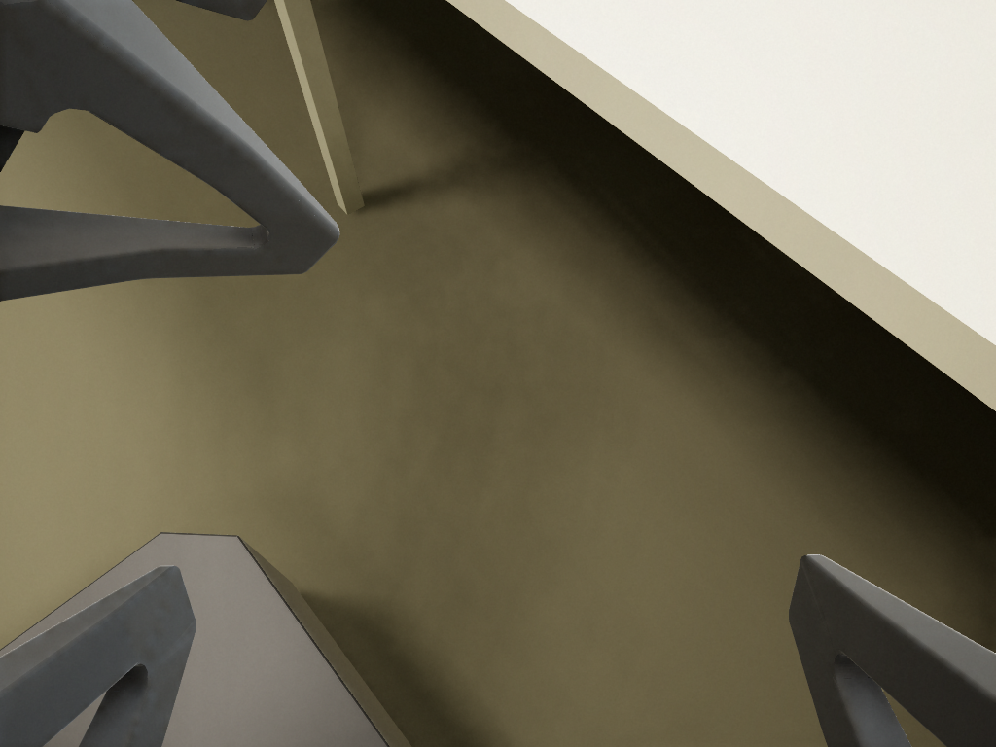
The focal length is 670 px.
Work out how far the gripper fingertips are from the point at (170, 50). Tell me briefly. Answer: 4 inches.
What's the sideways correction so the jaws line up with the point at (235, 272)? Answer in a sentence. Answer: My estimate is 2 inches to the left.
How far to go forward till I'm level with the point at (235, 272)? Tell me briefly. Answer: The point at (235, 272): 2 inches.
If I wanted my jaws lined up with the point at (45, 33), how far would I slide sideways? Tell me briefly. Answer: Maybe 2 inches to the left.
